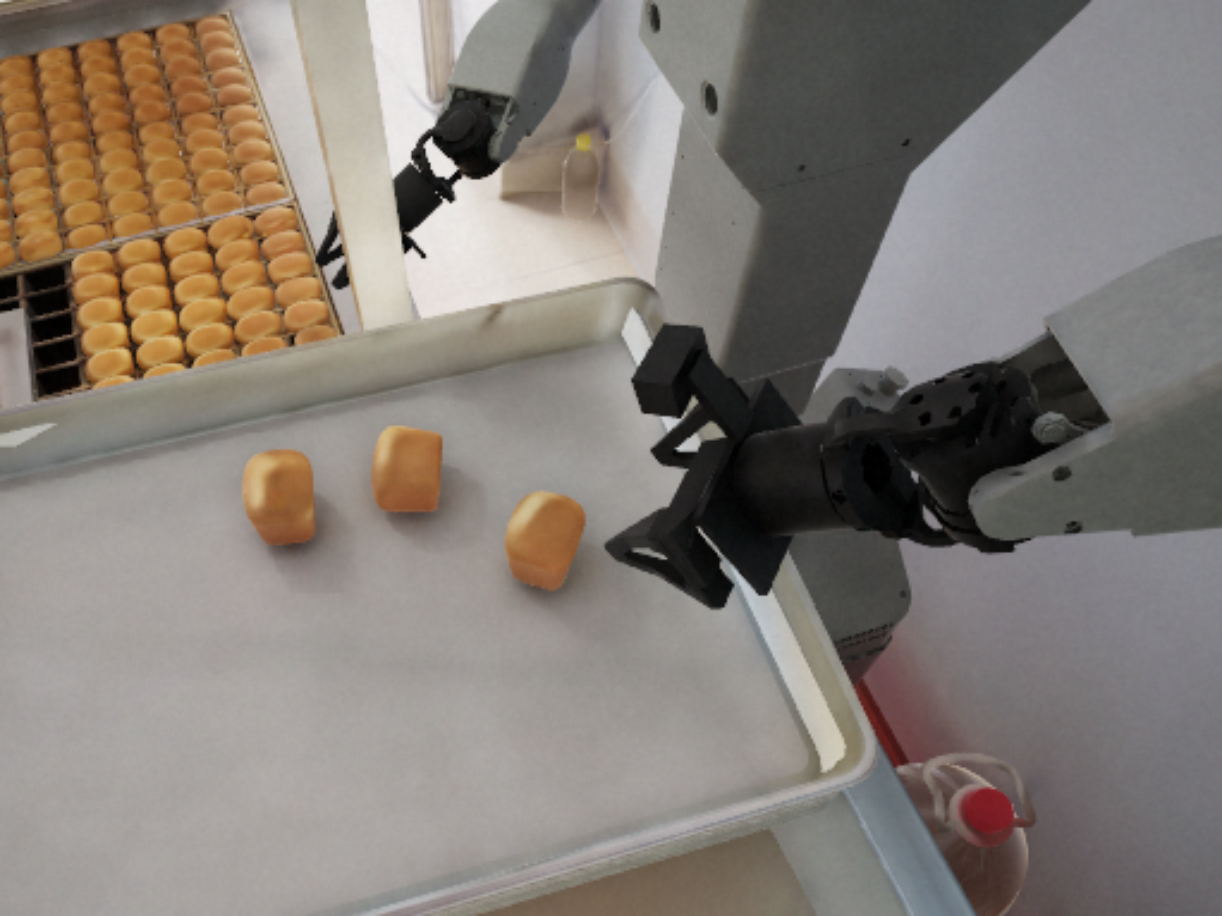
A grasp on the golden loaf at (548,524) requires a jaw opening of about 47 mm.
Measured point to point, the gridded baking mould at (269,130) and the white strip at (768,620) are 1238 mm apart.
For the golden loaf at (548,524) versus the gridded baking mould at (269,130), closer to the camera is the golden loaf.
From where the picture was taken, the white strip at (768,620) is about 657 mm away.
